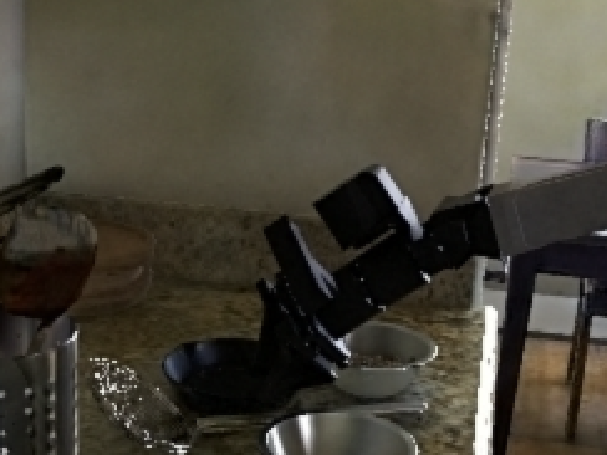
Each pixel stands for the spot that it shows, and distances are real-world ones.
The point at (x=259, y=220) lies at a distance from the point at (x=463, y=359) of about 1.2 ft.
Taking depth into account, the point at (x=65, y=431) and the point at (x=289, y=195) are 2.4 ft apart.
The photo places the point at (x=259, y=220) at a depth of 4.9 ft.
